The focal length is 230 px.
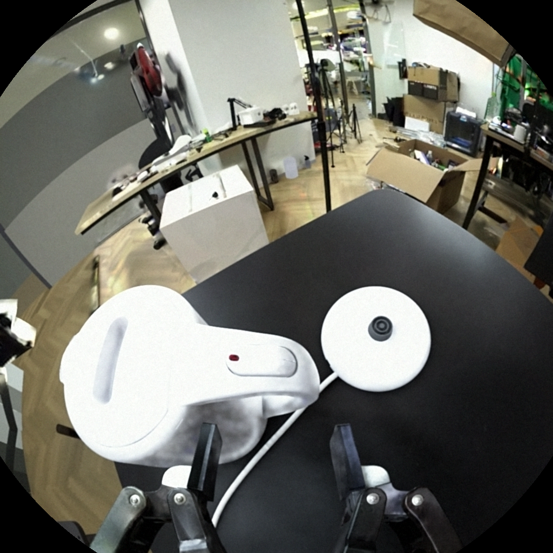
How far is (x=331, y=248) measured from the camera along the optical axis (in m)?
0.357

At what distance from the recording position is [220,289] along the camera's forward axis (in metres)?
0.346

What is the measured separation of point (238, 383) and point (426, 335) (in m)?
0.225

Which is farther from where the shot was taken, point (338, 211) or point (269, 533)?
point (338, 211)

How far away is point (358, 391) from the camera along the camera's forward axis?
0.212 meters

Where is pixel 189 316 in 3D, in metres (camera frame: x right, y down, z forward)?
(-0.050, 0.023, 0.123)

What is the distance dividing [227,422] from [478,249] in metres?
0.448

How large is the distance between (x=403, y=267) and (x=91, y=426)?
384 millimetres

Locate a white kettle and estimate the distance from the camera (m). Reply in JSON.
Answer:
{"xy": [221, 376], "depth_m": 0.098}

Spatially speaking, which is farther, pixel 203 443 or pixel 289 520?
pixel 289 520

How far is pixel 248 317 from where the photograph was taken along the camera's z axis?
11.93 inches

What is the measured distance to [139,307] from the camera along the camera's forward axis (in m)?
0.129

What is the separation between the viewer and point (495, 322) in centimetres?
20.7

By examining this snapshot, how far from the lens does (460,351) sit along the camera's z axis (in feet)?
0.668

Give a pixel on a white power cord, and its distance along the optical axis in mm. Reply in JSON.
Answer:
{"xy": [251, 464], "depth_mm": 174}

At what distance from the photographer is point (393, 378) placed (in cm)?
19.7

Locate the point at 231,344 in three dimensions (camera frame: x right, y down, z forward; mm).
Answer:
(-23, 34, 109)

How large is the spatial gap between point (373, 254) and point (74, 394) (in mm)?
387
